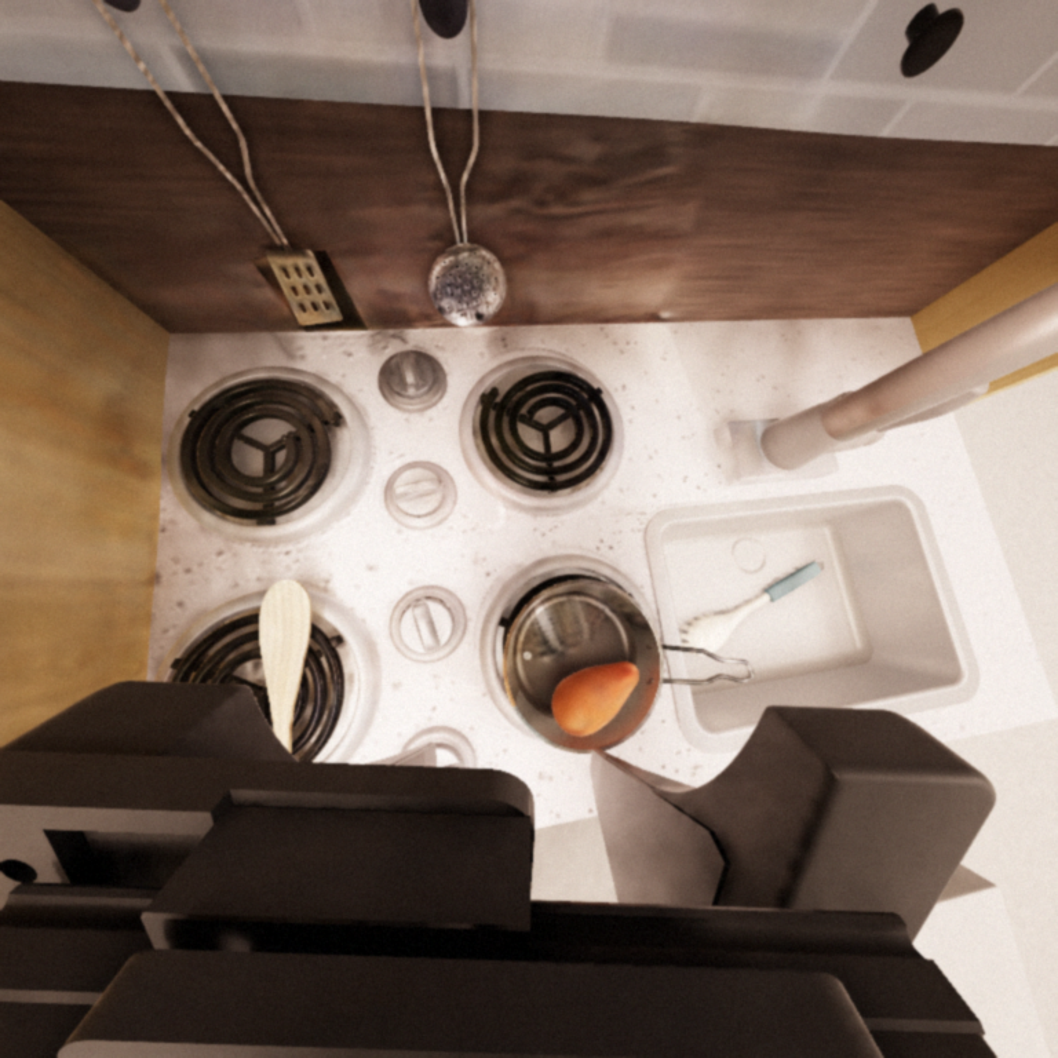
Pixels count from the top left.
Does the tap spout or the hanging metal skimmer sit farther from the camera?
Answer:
hanging metal skimmer
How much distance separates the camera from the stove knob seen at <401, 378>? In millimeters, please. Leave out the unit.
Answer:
257
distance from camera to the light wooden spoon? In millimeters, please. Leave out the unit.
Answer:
212
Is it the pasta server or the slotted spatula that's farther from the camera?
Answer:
pasta server
